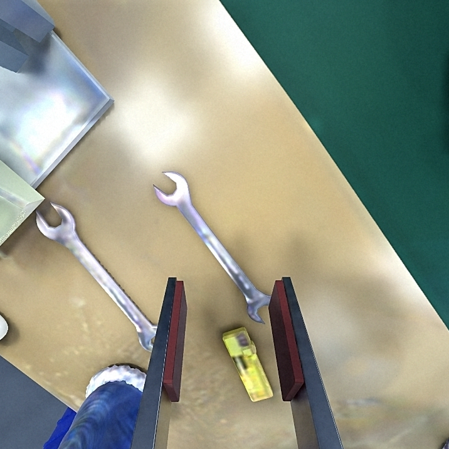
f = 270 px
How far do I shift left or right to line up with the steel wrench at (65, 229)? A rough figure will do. left: 14 cm
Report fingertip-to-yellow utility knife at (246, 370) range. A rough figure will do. 19 cm
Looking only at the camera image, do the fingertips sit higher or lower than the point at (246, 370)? higher
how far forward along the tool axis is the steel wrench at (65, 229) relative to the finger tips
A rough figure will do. 10 cm
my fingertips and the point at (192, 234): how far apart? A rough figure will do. 12 cm
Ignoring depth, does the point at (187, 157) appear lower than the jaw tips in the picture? no
